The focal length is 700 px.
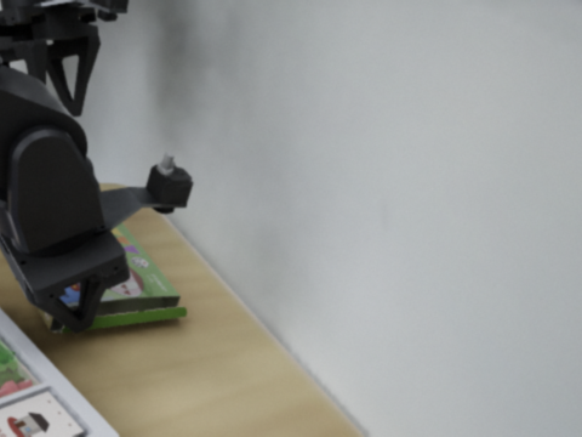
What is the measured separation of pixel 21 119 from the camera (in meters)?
0.399

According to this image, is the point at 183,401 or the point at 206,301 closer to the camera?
the point at 183,401

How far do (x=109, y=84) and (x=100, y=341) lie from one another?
0.433 m

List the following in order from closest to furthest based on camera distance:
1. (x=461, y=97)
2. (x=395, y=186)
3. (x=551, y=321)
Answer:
(x=551, y=321)
(x=461, y=97)
(x=395, y=186)

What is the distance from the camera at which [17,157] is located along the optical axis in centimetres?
40.0

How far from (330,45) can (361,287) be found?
0.211m

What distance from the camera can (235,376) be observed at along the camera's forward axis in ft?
1.936

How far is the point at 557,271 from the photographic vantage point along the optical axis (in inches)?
18.40

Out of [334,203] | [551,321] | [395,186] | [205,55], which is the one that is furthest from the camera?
[205,55]

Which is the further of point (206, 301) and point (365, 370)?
point (206, 301)

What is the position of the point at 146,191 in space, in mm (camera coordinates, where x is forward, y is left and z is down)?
(525, 109, -21)

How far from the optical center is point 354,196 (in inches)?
23.45

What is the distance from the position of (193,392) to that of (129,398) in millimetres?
54

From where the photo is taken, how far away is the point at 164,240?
74.7cm

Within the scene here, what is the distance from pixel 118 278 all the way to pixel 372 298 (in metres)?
0.216

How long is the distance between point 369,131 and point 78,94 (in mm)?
300

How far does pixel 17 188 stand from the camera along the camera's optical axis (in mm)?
411

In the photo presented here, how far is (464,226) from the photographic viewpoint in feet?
1.699

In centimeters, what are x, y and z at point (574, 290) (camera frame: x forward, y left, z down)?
(46.0, -18.4, 4.7)

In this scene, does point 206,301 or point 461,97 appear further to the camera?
point 206,301

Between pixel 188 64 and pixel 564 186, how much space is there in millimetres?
447

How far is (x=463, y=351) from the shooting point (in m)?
0.522

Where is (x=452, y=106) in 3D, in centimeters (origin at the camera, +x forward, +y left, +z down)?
(52.1, -12.0, -8.3)
